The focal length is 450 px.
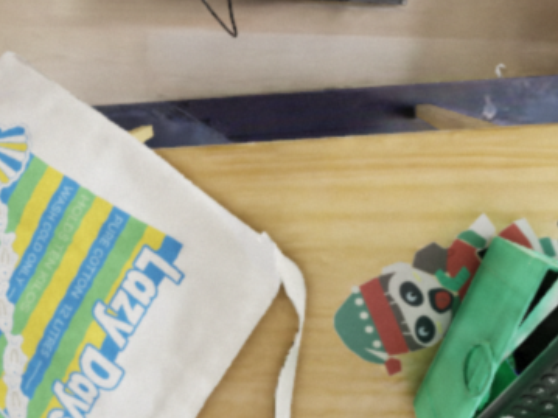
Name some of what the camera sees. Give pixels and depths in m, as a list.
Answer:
- tote bag (61, 302): 0.326 m

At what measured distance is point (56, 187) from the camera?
29.7cm

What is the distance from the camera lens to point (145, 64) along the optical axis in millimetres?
1185

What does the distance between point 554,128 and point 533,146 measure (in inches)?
0.62

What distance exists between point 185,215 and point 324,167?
9.8cm

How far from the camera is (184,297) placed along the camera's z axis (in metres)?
0.322

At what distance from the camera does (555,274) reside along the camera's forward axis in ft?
0.926

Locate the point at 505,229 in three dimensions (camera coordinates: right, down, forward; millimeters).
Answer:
(139, 8, 308)

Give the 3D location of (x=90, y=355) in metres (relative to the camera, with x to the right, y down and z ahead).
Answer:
(-0.137, 0.100, 0.334)

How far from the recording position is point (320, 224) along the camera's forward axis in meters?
0.310

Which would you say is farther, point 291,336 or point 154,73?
point 154,73

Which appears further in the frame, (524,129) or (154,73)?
(154,73)

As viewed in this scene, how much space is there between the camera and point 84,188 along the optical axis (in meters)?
0.297

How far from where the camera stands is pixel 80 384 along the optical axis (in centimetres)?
34.5

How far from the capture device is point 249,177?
0.991 feet

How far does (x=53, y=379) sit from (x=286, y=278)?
196 mm

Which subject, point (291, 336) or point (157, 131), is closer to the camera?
point (291, 336)

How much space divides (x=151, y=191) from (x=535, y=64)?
1200 mm
